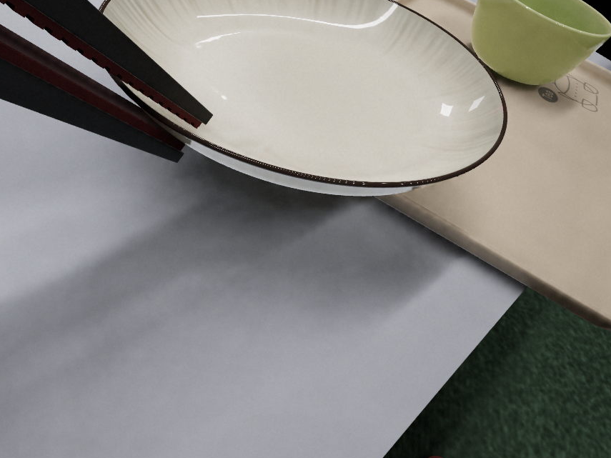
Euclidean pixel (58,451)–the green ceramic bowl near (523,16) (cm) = 39.8
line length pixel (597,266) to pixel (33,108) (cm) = 28.3
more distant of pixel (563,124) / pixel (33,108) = pixel (563,124)
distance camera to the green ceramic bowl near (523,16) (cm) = 31.4
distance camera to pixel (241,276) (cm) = 17.4
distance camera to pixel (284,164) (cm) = 15.7
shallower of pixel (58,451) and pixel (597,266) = pixel (58,451)
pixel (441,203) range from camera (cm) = 23.4
